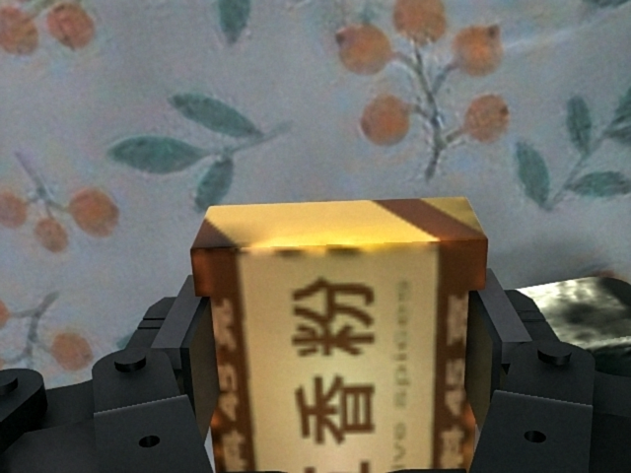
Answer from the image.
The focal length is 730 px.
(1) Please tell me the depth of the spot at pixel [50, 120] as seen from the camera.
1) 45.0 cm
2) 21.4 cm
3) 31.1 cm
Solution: 3) 31.1 cm
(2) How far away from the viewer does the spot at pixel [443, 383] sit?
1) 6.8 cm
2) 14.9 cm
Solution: 2) 14.9 cm
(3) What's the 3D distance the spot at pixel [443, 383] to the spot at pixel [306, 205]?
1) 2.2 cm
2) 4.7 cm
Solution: 2) 4.7 cm
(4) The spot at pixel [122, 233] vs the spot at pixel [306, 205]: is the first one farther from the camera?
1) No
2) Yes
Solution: 2) Yes
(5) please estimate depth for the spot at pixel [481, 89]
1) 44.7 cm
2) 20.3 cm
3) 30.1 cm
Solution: 3) 30.1 cm
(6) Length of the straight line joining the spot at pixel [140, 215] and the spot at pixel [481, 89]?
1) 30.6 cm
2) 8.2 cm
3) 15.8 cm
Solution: 3) 15.8 cm
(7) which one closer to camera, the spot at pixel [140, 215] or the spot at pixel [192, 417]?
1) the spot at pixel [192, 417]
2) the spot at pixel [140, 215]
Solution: 1) the spot at pixel [192, 417]
